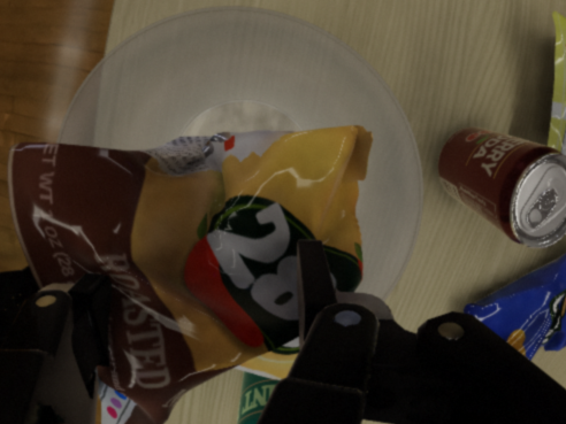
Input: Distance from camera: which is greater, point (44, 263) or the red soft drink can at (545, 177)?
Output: The red soft drink can at (545, 177)
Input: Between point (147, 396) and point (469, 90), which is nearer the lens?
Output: Point (147, 396)
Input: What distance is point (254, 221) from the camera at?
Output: 10.5 centimeters
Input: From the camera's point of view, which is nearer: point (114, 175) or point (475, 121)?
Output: Point (114, 175)
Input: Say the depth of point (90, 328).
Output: 7.4 centimeters
